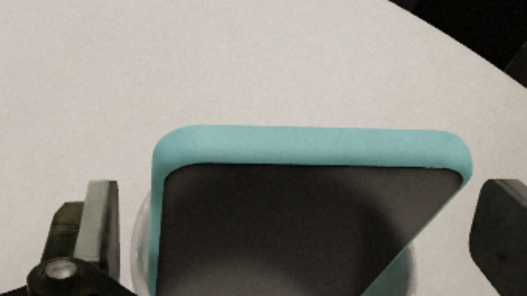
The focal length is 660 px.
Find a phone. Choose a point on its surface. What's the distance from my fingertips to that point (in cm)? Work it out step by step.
Where the fingertips would meet: at (286, 192), depth ≈ 17.1 cm
Phone: at (290, 250), depth ≈ 17.9 cm
Ahead = object depth − fingertip depth = 17.9 − 17.1 = 0.8 cm
Right of the fingertips ≈ 0.2 cm
Down from the fingertips ≈ 1.5 cm
Distance = √(ahead² + right² + down²) = √(0.8² + 0.2² + 1.5²) = 1.7 cm
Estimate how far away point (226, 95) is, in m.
0.329
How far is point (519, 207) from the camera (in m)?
0.139
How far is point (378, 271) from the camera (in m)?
0.193
